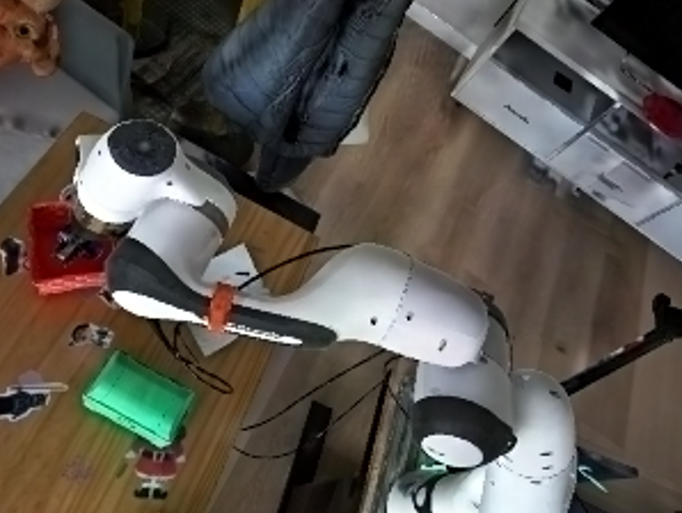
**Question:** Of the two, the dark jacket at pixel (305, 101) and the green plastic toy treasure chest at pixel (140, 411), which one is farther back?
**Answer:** The dark jacket.

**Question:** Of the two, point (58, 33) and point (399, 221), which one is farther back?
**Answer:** Point (399, 221).

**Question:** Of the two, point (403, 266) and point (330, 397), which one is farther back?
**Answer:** Point (330, 397).

